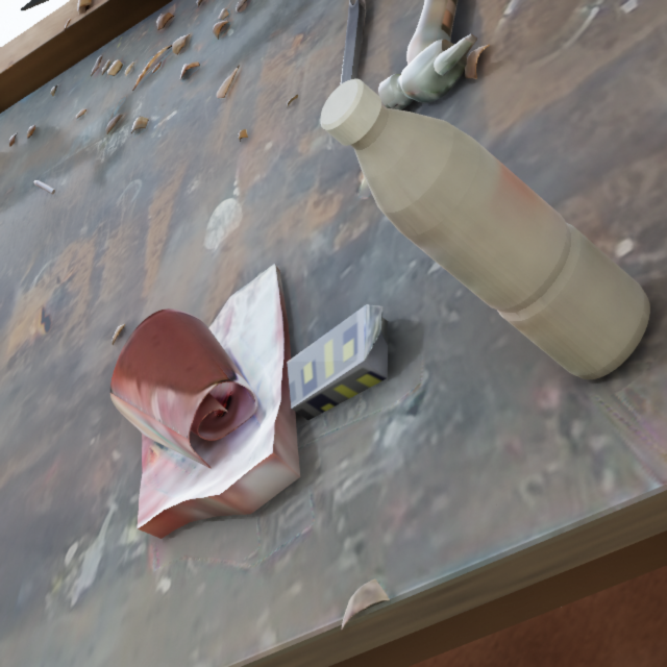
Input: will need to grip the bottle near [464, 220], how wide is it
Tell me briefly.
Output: 0.2 ft or so.
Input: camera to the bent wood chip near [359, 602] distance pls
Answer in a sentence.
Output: It's 4.7 ft away.
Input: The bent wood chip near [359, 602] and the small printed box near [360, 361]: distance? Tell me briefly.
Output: About 0.6 ft.
